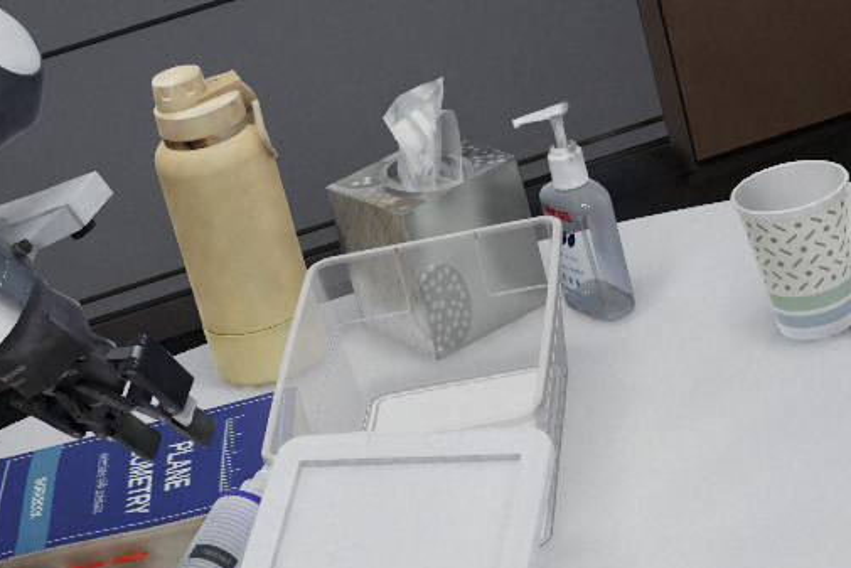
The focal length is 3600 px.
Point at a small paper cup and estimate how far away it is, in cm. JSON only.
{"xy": [787, 223], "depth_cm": 263.7}
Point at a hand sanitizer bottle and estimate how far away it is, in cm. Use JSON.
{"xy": [607, 280], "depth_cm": 278.3}
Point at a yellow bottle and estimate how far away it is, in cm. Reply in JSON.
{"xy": [228, 208], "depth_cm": 279.8}
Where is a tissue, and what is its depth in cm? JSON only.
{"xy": [418, 128], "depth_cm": 277.9}
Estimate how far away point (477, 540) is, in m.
2.365
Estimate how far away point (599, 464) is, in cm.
260.1
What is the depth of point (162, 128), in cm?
279.9
